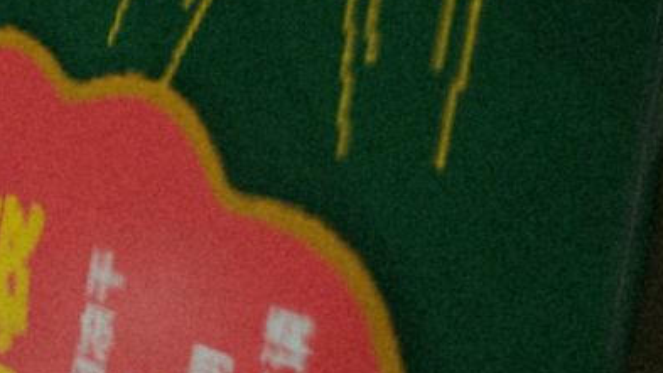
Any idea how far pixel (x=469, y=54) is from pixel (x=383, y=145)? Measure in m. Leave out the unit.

0.015

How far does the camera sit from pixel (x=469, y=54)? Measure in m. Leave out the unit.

0.112

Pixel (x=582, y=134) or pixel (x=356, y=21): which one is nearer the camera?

pixel (x=582, y=134)

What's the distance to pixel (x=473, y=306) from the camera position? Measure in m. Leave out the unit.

0.109

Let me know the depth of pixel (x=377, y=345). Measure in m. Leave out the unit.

0.117

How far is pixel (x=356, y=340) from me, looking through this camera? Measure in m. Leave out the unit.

0.119

